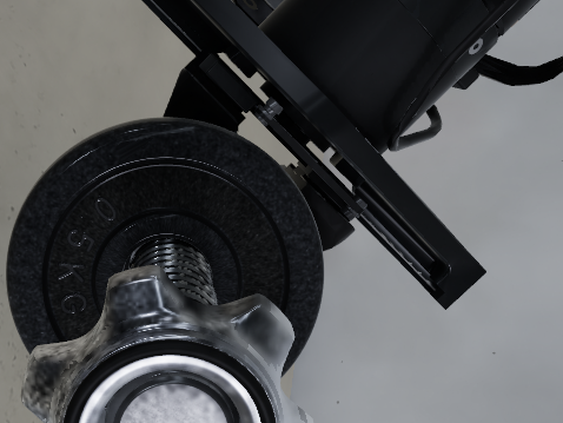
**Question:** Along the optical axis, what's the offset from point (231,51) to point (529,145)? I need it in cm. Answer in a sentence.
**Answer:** The camera's distance to point (529,145) is greater than its distance to point (231,51) by 52.7 centimetres.

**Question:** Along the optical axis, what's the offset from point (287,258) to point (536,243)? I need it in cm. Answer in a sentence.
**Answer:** The camera's distance to point (536,243) is greater than its distance to point (287,258) by 48.8 centimetres.

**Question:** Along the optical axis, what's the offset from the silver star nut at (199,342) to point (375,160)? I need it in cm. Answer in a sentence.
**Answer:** The camera's distance to point (375,160) is greater than its distance to the silver star nut at (199,342) by 11.6 centimetres.

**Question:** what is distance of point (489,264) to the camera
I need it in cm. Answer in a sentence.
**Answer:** Point (489,264) appears at a camera distance of 73.2 centimetres.

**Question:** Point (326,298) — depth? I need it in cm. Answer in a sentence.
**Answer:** Point (326,298) has a depth from the camera of 77.8 centimetres.

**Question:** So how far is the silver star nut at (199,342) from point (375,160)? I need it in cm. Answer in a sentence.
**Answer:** distance from the silver star nut at (199,342) to point (375,160) is roughly 12.9 centimetres

